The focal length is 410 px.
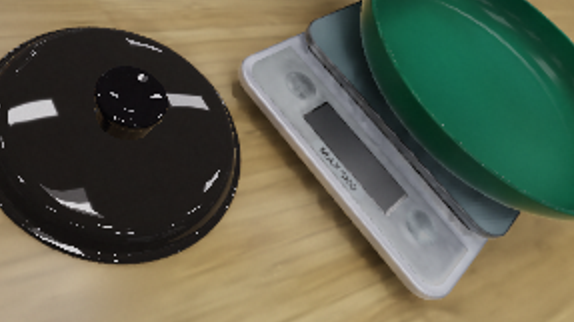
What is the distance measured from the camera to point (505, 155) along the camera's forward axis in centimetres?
27.9

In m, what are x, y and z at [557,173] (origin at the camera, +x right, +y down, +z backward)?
(0.144, 0.008, -0.298)

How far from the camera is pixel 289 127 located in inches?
8.40

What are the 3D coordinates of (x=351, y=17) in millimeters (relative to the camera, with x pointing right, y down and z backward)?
(30, -86, -274)

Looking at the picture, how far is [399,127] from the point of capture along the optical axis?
0.244 metres

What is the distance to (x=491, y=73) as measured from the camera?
1.051 ft

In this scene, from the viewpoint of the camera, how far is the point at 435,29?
1.028 feet

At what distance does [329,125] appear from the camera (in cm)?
22.9

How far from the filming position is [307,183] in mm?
225

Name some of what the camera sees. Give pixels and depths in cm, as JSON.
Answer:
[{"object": "green plate", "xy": [517, 147], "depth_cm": 29.0}]

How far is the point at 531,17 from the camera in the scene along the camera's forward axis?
35.0 centimetres
